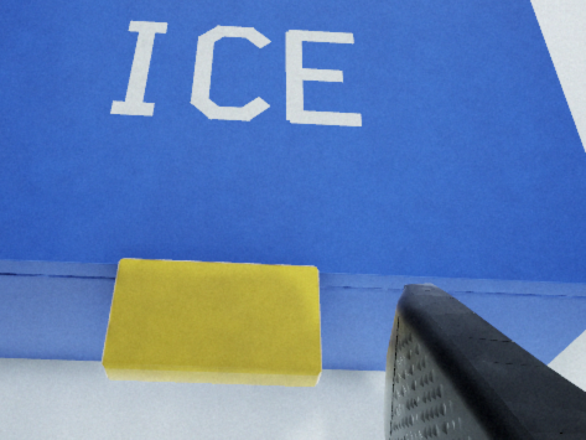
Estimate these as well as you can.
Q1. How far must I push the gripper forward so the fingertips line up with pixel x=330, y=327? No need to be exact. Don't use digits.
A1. Six centimetres.

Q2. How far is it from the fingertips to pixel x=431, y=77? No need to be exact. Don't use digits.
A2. Eleven centimetres.

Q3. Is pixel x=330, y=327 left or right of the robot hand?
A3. Right.

